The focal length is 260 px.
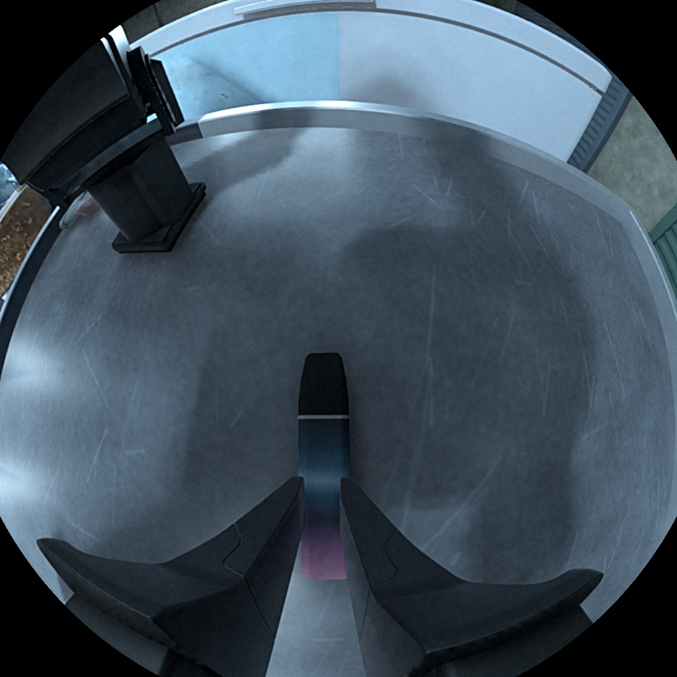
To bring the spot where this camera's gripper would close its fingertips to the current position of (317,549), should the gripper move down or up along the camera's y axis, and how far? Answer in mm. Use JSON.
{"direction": "down", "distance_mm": 29}

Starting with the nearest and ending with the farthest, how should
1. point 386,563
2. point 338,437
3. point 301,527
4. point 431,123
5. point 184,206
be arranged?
1. point 386,563
2. point 301,527
3. point 338,437
4. point 184,206
5. point 431,123

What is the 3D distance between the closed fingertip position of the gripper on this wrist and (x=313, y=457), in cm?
1.3

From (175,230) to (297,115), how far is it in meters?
0.17

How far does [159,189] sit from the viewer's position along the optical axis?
11.5 centimetres

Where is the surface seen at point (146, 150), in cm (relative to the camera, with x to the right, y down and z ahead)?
(-10.7, -10.5, 9.2)

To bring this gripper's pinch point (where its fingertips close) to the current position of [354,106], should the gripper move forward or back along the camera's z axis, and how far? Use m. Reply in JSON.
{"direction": "forward", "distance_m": 0.096}

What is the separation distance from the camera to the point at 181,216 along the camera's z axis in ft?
0.47

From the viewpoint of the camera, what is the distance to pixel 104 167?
0.269ft

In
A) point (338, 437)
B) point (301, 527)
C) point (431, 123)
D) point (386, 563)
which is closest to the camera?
point (386, 563)

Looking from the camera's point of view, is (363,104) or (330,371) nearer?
(330,371)

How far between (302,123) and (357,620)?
0.33 metres

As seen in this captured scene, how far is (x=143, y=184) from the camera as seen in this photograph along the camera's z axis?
0.10 metres

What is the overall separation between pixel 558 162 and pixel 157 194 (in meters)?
0.35

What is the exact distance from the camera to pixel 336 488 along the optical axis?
8.8 centimetres

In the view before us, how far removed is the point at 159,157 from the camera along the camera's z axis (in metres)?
0.10

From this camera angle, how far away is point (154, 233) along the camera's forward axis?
0.14 metres

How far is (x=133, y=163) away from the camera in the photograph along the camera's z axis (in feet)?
0.29

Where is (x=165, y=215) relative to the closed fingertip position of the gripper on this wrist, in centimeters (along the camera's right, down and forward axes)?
(-10.3, -13.1, 4.7)

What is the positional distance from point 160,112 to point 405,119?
0.20 metres

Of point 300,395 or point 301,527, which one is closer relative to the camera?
point 301,527

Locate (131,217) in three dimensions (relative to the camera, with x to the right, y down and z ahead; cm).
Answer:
(-13.0, -7.6, 11.7)

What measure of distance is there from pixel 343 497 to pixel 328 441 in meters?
0.03

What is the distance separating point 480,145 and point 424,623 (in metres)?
0.30

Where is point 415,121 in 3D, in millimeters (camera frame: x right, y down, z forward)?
(72, -201, 180)

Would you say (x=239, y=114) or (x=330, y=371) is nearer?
(x=330, y=371)

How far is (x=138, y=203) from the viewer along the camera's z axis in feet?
0.37
